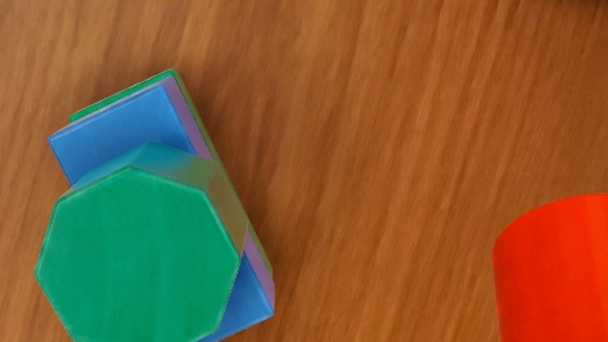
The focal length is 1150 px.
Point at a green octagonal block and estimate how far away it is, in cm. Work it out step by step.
Pixel: (172, 238)
Opposite edges: (49, 222), (234, 278)
Size in pixels = √((234 − 49)² + (278 − 222)²) = 193 px
True size ≈ 3.7 cm
Depth = focal length × true size ÷ size in pixels = 1150 × 3.7 ÷ 193 = 22.0 cm
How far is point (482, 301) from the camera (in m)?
0.321
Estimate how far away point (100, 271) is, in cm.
22.5
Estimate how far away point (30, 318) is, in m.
0.313
